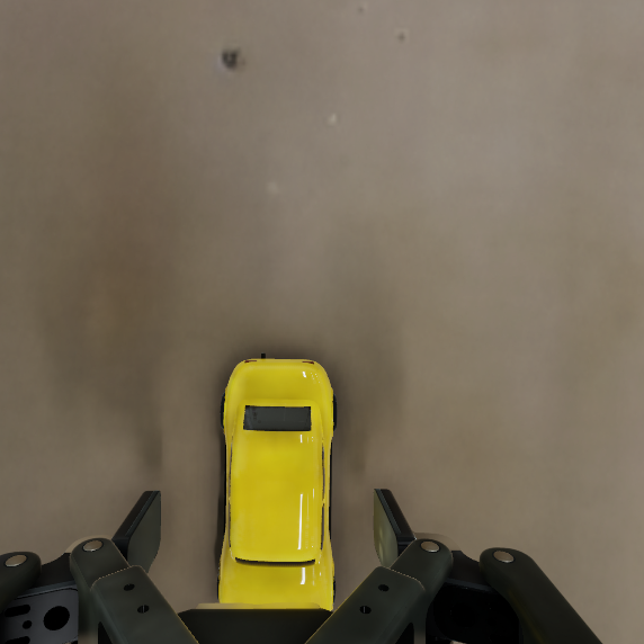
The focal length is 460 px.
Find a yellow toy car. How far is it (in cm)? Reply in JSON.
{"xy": [282, 521], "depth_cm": 16.0}
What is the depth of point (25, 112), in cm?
20.3
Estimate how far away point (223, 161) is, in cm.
20.1
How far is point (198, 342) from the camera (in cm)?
19.9
